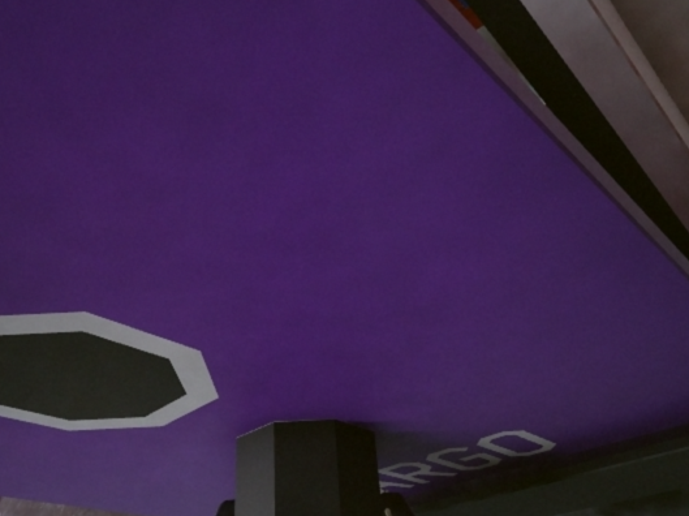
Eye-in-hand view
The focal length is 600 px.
**Question:** From where this photo was taken, how far away is the spot at (x=194, y=322)? I need it in millimetres. Use a full sentence.
**Answer:** The camera's distance to the spot at (x=194, y=322) comes out to 63 mm.

**Question:** please estimate depth for the spot at (x=300, y=163)
I need it in millimetres. Use a full sentence.
**Answer:** The estimated depth of the spot at (x=300, y=163) from the camera is 45 mm.

**Question:** Measure the straight-line distance from the spot at (x=495, y=100) to the spot at (x=73, y=433). I need it in millimetres. Use a full sentence.
**Answer:** As the crow flies, the spot at (x=495, y=100) to the spot at (x=73, y=433) is 78 mm.

**Question:** what is distance of the spot at (x=563, y=377) to the camera
I need it in millimetres. Use a full sentence.
**Answer:** The camera's distance to the spot at (x=563, y=377) comes out to 82 mm.

